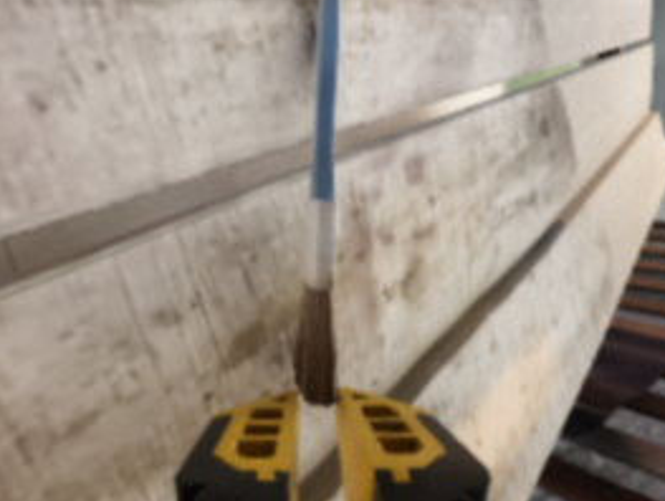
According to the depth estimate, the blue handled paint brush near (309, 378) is 14.9cm from the camera.
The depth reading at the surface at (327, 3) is 14.9cm.
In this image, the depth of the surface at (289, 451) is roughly 10.5cm.
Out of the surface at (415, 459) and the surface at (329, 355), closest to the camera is the surface at (415, 459).
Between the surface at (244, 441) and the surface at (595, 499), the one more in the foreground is the surface at (244, 441).
